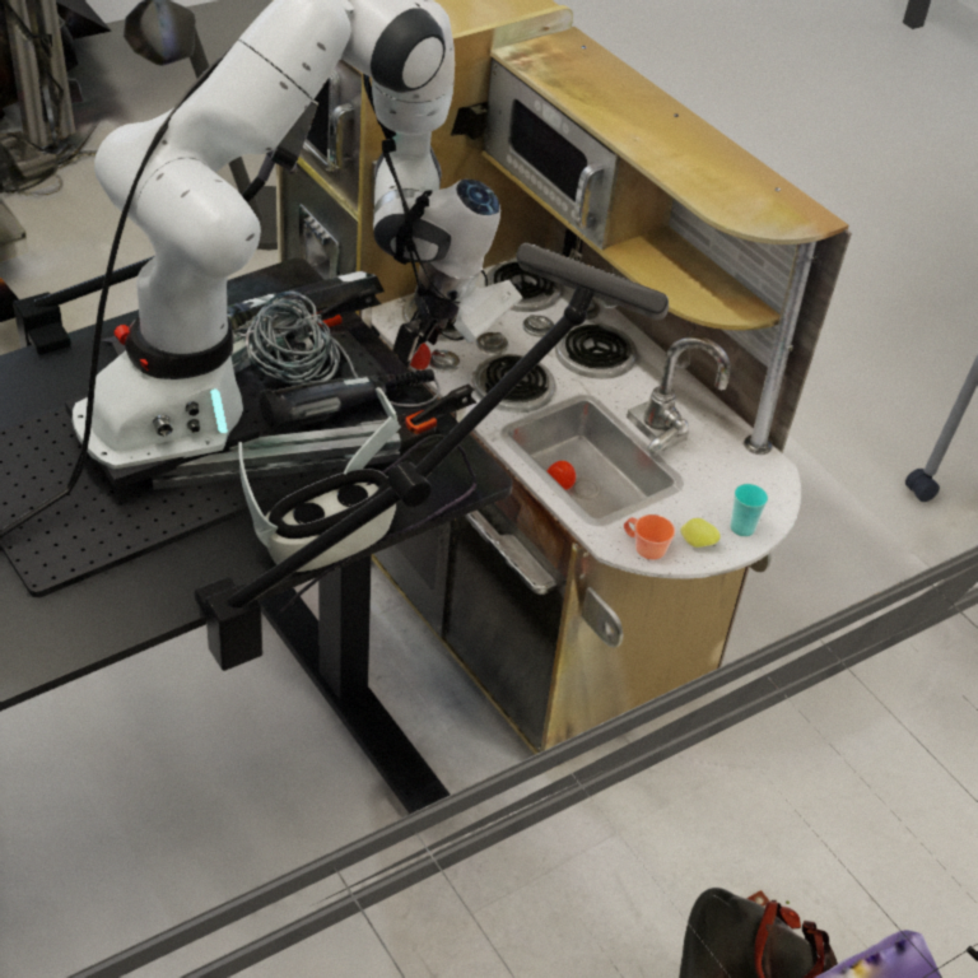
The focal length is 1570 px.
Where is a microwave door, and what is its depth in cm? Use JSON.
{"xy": [573, 154], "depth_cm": 236.5}
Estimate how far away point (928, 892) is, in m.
2.56
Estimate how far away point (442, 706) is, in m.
2.75
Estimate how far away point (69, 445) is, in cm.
212.2
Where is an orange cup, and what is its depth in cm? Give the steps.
Pixel: (650, 530)
Opposite edges: (638, 552), (657, 514)
Size in pixels = √((657 − 638)² + (552 − 514)²) = 42 px
Physical size ≈ 6.1 cm
Distance = focal length × physical size ÷ size in pixels = 1570 × 6.1 ÷ 42 = 228.0 cm
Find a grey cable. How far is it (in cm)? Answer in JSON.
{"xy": [282, 310], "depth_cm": 227.7}
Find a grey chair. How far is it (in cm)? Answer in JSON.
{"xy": [920, 478], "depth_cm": 321.5}
